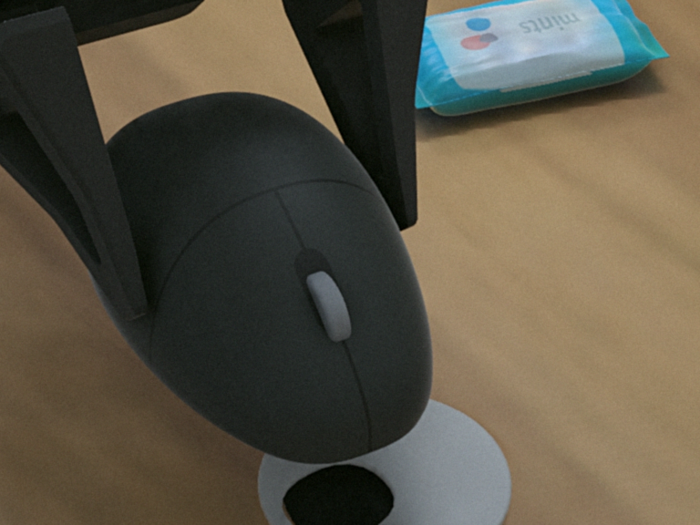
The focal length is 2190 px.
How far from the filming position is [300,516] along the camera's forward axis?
0.59m

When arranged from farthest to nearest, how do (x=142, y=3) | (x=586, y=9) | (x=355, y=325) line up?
(x=586, y=9) > (x=142, y=3) > (x=355, y=325)

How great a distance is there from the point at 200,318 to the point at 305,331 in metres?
0.03

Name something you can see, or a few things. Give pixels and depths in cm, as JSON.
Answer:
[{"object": "black computer mouse", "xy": [311, 353], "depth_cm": 52.1}]

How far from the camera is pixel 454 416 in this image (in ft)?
2.01

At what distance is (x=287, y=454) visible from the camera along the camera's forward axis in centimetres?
52.5

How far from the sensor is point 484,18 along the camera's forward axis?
732 millimetres

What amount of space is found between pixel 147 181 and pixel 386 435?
0.284ft

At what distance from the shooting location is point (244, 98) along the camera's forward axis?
22.20 inches

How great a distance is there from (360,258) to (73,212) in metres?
0.07

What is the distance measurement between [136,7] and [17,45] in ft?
0.22

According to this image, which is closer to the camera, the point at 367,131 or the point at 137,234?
the point at 137,234

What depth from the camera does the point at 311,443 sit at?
1.712ft

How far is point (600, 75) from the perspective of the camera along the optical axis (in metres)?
0.73

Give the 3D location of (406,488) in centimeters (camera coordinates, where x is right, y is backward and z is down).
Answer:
(1.5, -59.2, 6.1)

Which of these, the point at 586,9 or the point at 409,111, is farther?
the point at 586,9

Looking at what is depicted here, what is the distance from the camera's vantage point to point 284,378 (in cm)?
51.9

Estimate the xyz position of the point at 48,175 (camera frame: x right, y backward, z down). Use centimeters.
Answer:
(-7.6, -55.0, -2.2)
